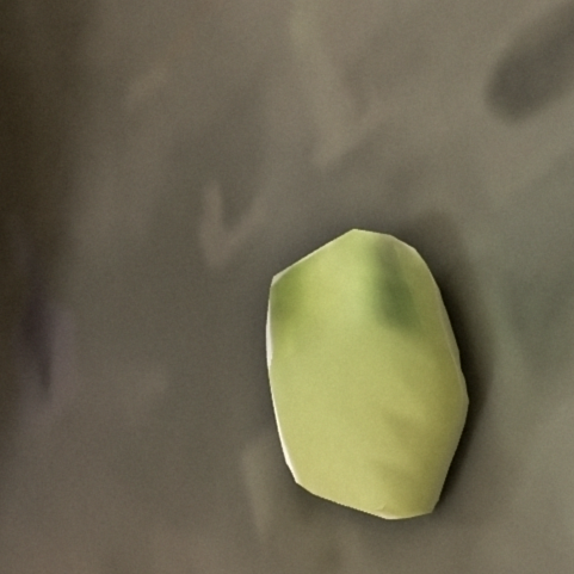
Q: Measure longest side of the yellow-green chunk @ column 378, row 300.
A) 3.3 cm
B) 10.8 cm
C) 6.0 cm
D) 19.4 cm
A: A) 3.3 cm
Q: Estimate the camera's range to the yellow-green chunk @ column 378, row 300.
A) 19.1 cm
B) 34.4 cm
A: A) 19.1 cm
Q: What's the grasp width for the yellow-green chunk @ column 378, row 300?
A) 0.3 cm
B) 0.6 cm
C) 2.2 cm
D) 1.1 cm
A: C) 2.2 cm
